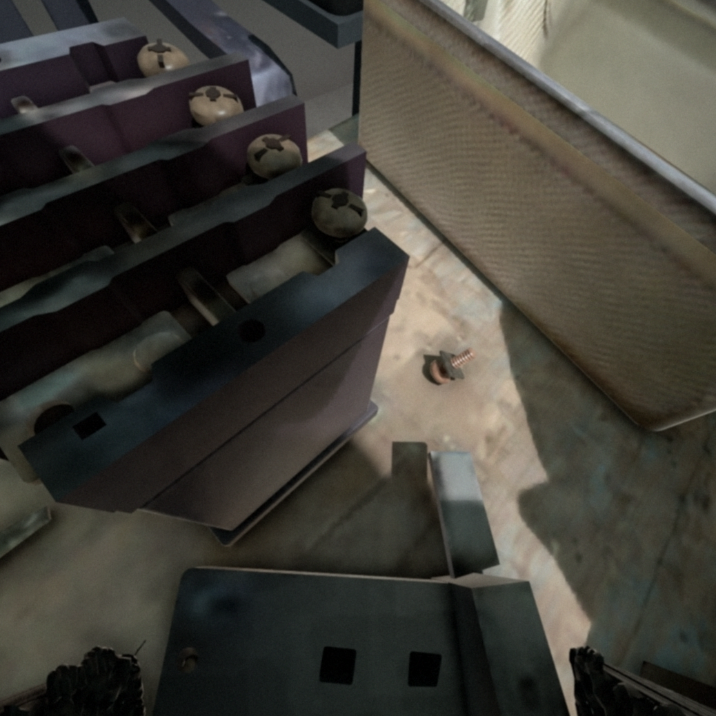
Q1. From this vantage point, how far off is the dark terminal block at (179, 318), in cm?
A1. 6

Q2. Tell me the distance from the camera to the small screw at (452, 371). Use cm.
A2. 11

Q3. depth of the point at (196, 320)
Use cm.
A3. 6

